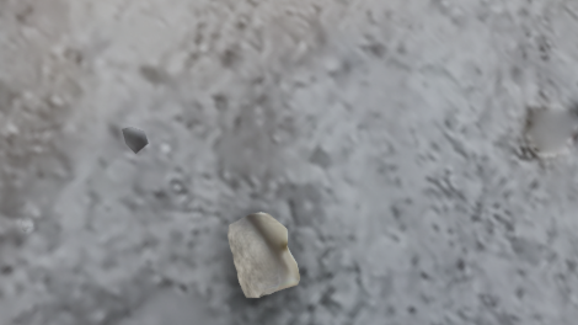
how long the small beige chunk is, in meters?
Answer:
0.040m
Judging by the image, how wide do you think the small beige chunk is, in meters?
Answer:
0.028m
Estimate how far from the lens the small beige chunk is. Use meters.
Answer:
0.325m
